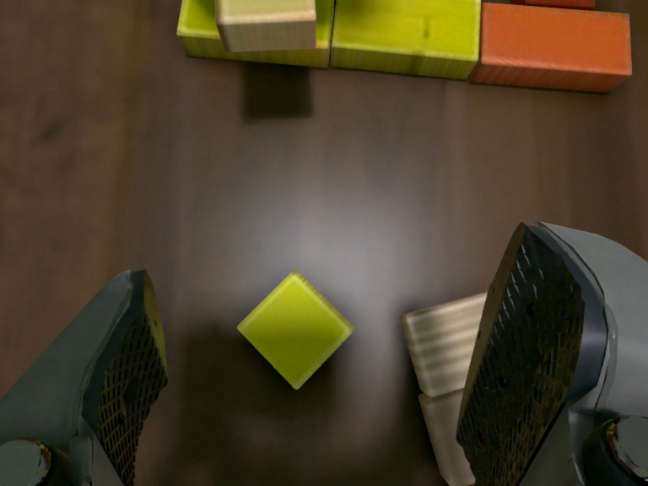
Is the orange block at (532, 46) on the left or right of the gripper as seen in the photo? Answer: Right.
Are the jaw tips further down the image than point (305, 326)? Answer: No.
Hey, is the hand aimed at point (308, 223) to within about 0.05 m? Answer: Yes.
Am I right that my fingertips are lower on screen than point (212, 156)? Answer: Yes.
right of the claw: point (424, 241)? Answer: Yes.
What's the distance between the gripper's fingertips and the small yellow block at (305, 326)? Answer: Approximately 0.058 m.
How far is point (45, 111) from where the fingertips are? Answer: Approximately 0.156 m.
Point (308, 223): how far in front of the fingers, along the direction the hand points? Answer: Approximately 0.069 m.
